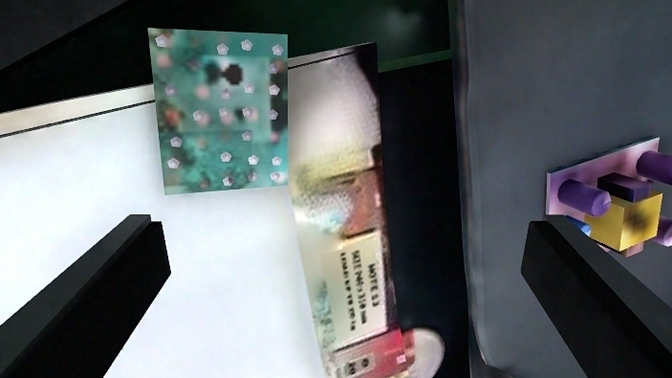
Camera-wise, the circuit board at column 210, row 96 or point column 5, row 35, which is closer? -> the circuit board at column 210, row 96
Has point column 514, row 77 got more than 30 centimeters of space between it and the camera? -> no
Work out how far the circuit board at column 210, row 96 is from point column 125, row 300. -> 8.6 centimeters
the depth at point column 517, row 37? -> 12.9 centimeters
